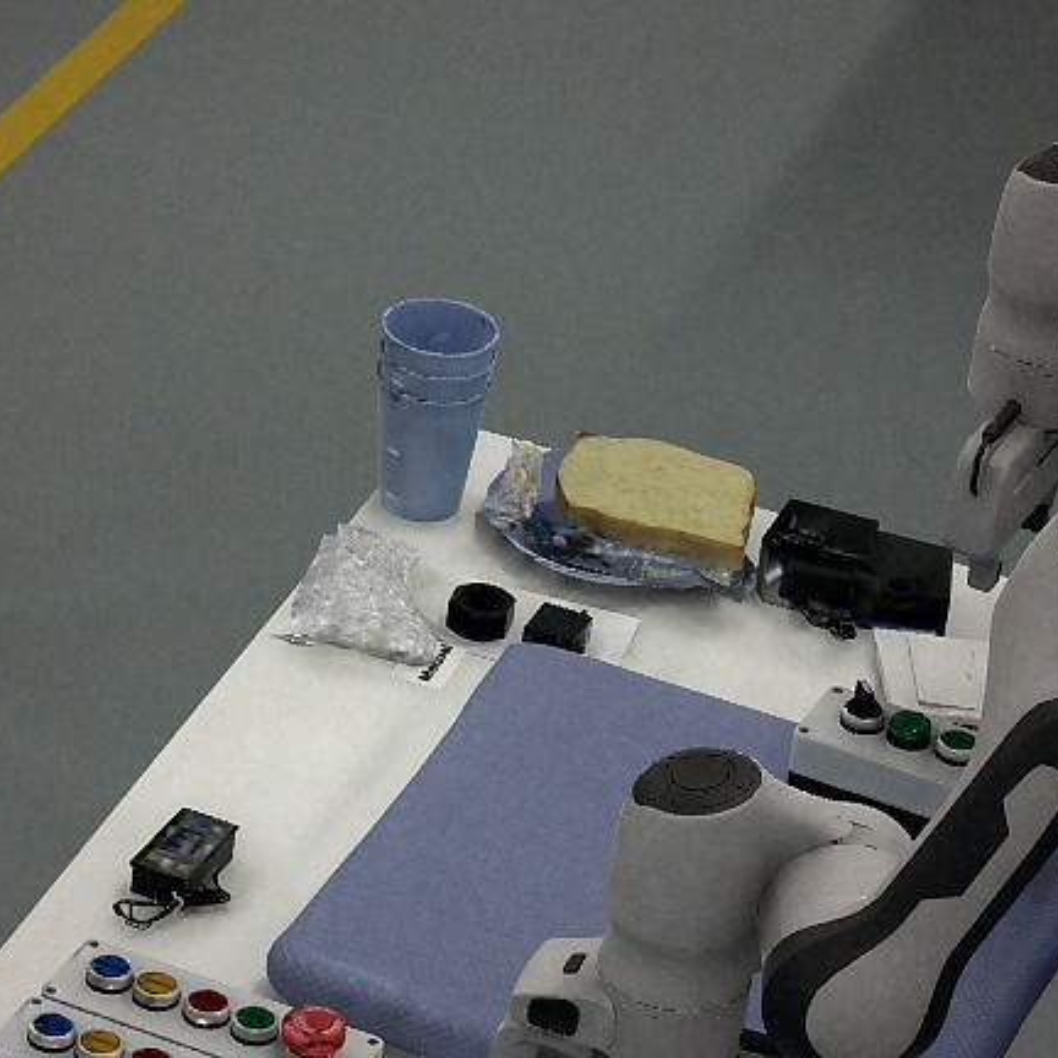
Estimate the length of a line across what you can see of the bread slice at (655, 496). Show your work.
True span ~ 14.3 cm
Edge pixels: (558, 472), (751, 520)
Span in the image = sqrt((751 - 558)**2 + (520 - 472)**2) = 199 px
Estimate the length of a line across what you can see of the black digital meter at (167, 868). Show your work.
True span ~ 6.6 cm
Edge pixels: (135, 856), (227, 892)
Span in the image = sqrt((227 - 135)**2 + (892 - 856)**2) = 99 px
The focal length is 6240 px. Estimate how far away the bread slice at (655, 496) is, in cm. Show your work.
Depth = focal length * true span / span in the image = 6240 * 14.3 / 199 = 448.4 cm
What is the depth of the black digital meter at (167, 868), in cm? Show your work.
Depth = focal length * true span / span in the image = 6240 * 6.6 / 99 = 416.0 cm
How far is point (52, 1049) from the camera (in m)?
3.761
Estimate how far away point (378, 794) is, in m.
4.164
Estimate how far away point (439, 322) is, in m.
4.464
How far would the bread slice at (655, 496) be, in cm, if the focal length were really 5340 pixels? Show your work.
Depth = focal length * true span / span in the image = 5340 * 14.3 / 199 = 383.7 cm
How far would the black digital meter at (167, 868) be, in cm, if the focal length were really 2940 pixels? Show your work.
Depth = focal length * true span / span in the image = 2940 * 6.6 / 99 = 196.0 cm
